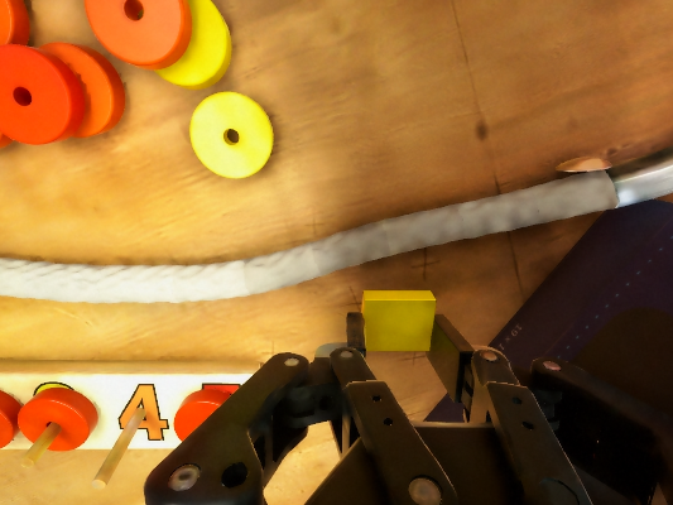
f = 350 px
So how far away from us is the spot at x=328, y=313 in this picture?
19.4 cm

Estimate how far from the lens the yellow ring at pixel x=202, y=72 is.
14.4 cm

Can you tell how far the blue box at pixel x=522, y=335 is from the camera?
18.4 cm

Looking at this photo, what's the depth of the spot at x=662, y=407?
11.4 cm

